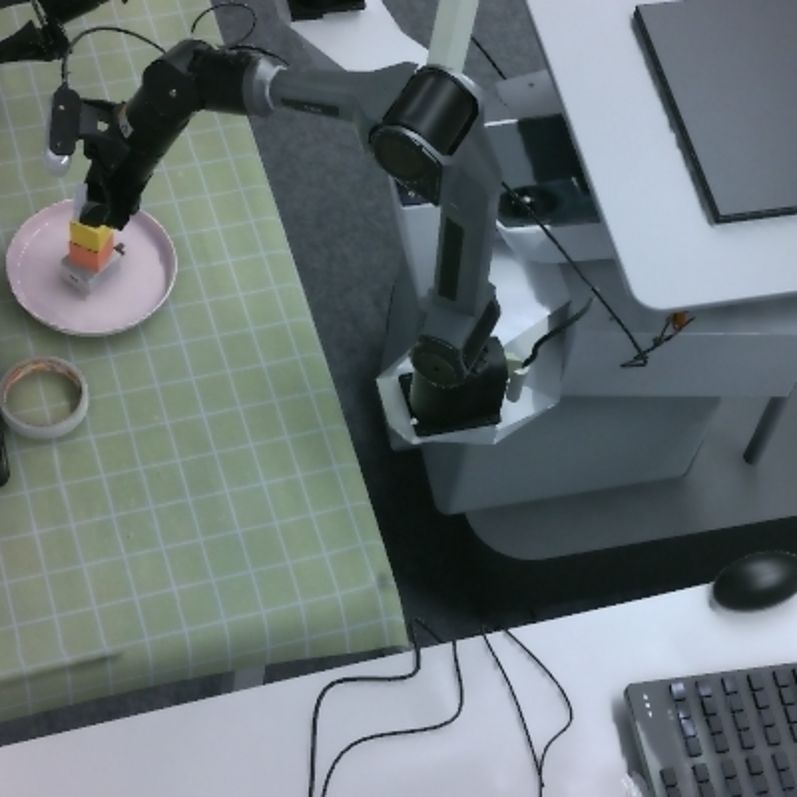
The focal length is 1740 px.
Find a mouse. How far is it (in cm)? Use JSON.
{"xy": [784, 574], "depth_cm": 178.3}
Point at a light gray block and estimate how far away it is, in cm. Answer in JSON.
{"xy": [112, 264], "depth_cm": 189.9}
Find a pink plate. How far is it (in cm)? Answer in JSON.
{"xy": [44, 250], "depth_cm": 192.7}
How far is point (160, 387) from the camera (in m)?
1.86
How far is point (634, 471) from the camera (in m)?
2.43
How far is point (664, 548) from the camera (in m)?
2.46
